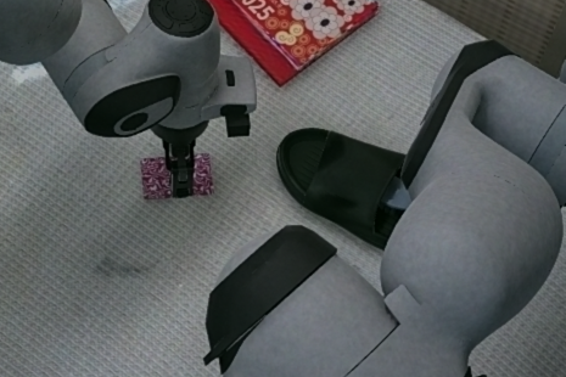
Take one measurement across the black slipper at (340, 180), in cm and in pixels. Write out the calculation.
Actual size ~ 10.5 cm
Opposite edges: (322, 217), (360, 141)
Size in pixels = sqrt((360 - 322)**2 + (217 - 141)**2) = 85 px
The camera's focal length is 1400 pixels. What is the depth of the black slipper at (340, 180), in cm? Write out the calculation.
Depth = focal length * actual size / size in pixels = 1400 * 10.5 / 85 = 172.9 cm
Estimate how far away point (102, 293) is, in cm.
166.7
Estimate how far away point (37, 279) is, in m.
1.677
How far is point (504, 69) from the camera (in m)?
1.253
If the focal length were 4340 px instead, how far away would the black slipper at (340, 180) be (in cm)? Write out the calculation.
Depth = focal length * actual size / size in pixels = 4340 * 10.5 / 85 = 536.1 cm
